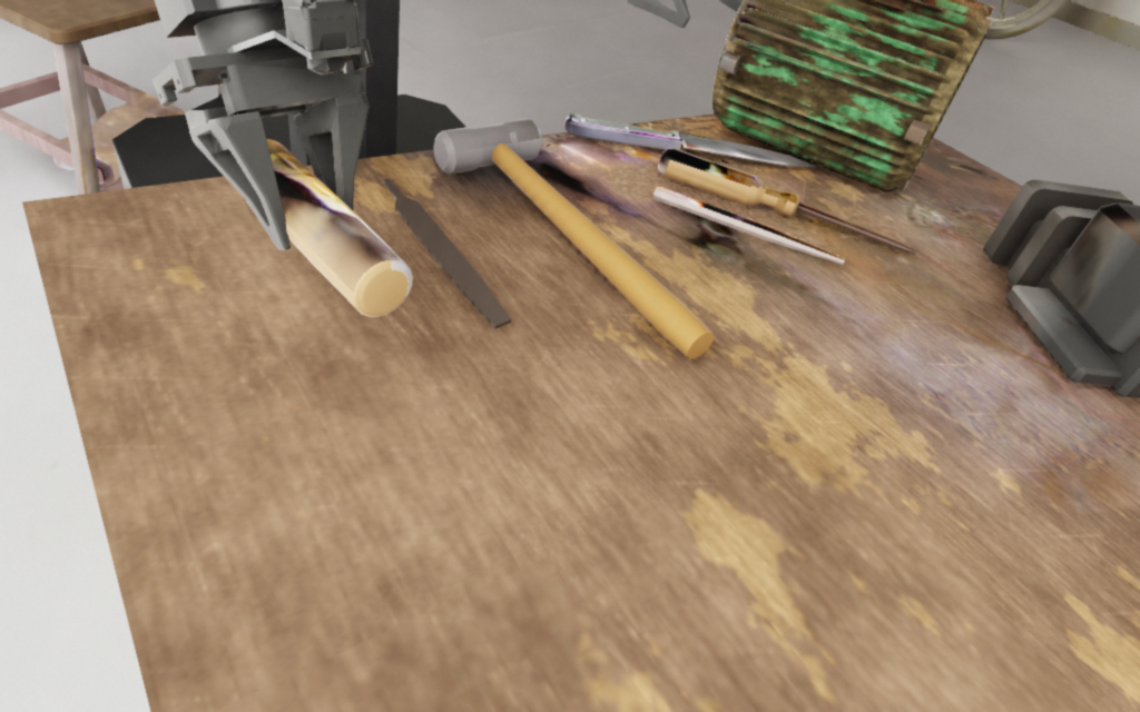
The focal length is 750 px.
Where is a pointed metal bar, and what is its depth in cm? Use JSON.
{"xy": [794, 244], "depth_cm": 65.4}
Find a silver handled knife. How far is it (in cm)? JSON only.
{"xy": [635, 134], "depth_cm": 74.7}
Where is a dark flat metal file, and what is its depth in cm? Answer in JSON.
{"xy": [416, 225], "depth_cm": 58.3}
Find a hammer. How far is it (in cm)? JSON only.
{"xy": [637, 288], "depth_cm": 53.8}
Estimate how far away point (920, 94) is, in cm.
66.2
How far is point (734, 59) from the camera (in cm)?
71.7
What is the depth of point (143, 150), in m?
1.233
